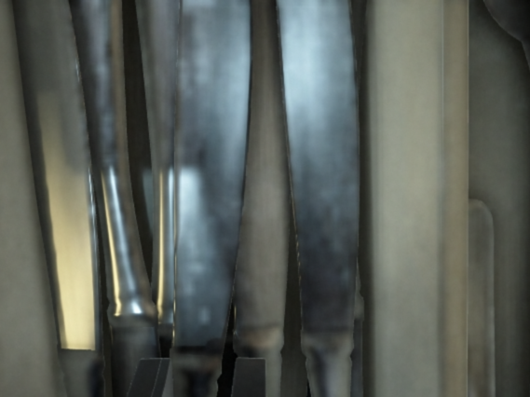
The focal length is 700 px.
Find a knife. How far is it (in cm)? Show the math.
Position in the image: (315, 79)
Edge pixels: (295, 230), (358, 226)
Size in pixels = sqrt((358 - 295)^2 + (230 - 226)^2) = 63 px
Real size: about 1.5 cm
Distance = focal length * real size / size in pixels = 700 * 1.5 / 63 = 16.7 cm
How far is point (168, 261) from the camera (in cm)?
16.7
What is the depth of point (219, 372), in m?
0.166
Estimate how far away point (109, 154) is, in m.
0.159
